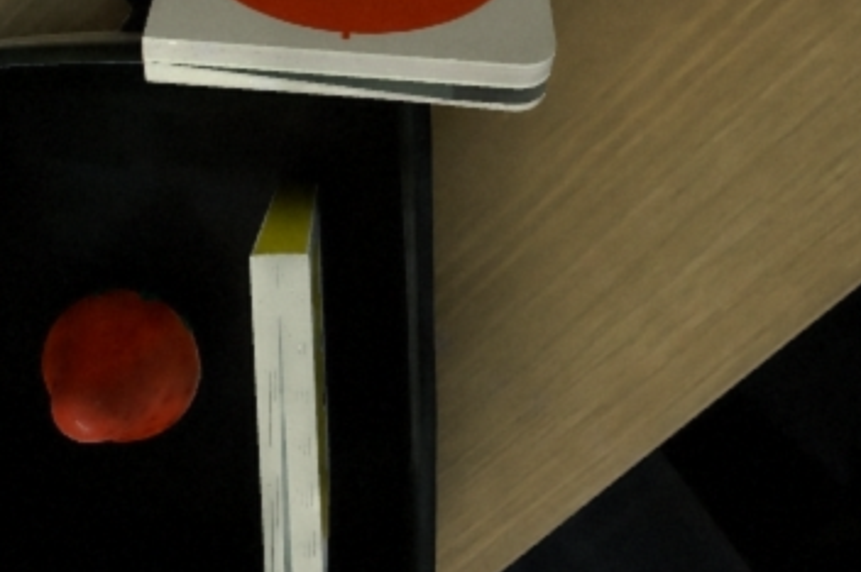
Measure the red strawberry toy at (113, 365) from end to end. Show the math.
Physical span: about 4.3 cm
Opposite edges: (46, 381), (198, 347)
Span in pixels = sqrt((198 - 46)^2 + (381 - 347)^2) = 156 px
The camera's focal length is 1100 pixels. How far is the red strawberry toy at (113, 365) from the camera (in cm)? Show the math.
Distance = focal length * physical span / span in pixels = 1100 * 4.3 / 156 = 30.3 cm
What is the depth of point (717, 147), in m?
0.33
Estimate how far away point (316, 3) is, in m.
0.25
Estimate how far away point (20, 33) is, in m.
0.32
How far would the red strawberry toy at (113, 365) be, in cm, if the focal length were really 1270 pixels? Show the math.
Distance = focal length * physical span / span in pixels = 1270 * 4.3 / 156 = 35.0 cm
